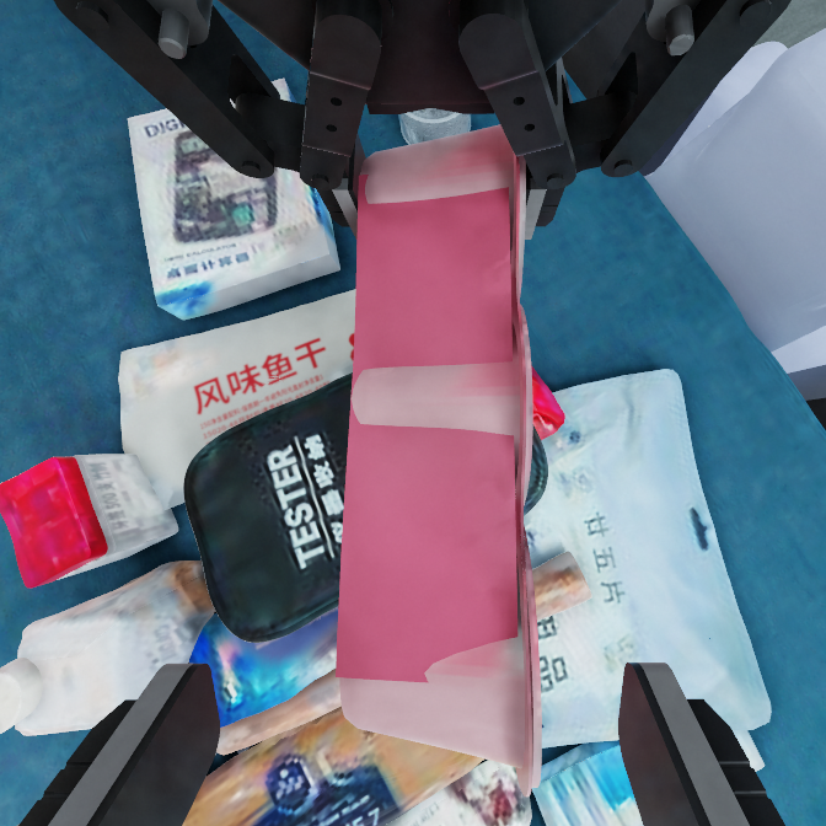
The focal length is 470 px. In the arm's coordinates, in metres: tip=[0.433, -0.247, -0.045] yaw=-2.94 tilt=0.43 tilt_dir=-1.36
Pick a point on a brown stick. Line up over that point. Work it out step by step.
Brown stick: at (322, 702)
Where the gripper would land: (430, 621)
Offset right in the image: about -0.076 m
Offset up in the image: about -0.107 m
Image right, in the arm's axes = (cos(yaw), sin(yaw)) = (cos(-2.94), sin(-2.94)) = (-0.980, -0.200)
Image up, in the arm's axes = (-sin(yaw), cos(yaw)) = (0.200, -0.980)
Move = offset right * image right + offset up * image up = -0.076 * (-0.980, -0.200) + (-0.107) * (0.200, -0.980) = (0.053, 0.120) m
Target = tip + move = (0.433, -0.247) + (0.053, 0.120) = (0.486, -0.127) m
Length of the move = sqrt(0.053^2 + 0.120^2) = 0.131 m
Lined up before moving (within 0.02 m)? 0.131 >= 0.02, so no
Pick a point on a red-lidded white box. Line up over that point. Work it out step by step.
Red-lidded white box: at (52, 530)
Where the gripper would land: (430, 621)
Offset right in the image: about -0.223 m
Offset up in the image: about 0.000 m
Image right, in the arm's axes = (cos(yaw), sin(yaw)) = (cos(-2.94), sin(-2.94)) = (-0.980, -0.200)
Image up, in the arm's axes = (-sin(yaw), cos(yaw)) = (0.200, -0.980)
Move = offset right * image right + offset up * image up = -0.223 * (-0.980, -0.200) + 0.000 * (0.200, -0.980) = (0.219, 0.045) m
Target = tip + move = (0.433, -0.247) + (0.219, 0.045) = (0.652, -0.202) m
Length of the move = sqrt(0.219^2 + 0.045^2) = 0.224 m
Lined up before moving (within 0.02 m)? 0.224 >= 0.02, so no
